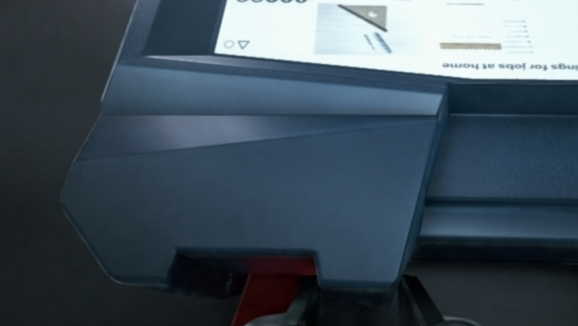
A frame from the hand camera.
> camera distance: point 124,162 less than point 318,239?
no
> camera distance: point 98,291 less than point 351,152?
no
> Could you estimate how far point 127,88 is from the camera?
roughly 13.0 cm
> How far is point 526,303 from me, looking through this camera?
roughly 13.2 cm
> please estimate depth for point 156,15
roughly 14.1 cm
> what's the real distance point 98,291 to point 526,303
roughly 24.6 cm
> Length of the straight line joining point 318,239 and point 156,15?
roughly 11.6 cm
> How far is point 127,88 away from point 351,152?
roughly 8.9 cm
